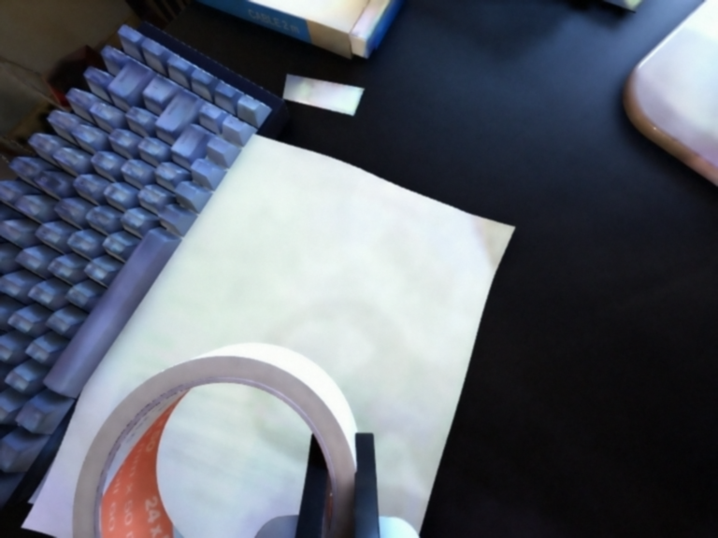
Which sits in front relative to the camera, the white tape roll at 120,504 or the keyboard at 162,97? The white tape roll
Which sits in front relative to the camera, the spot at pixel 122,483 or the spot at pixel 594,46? The spot at pixel 122,483
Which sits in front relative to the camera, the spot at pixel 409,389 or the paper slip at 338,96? The spot at pixel 409,389
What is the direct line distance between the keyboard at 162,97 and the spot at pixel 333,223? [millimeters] Approx. 144 mm
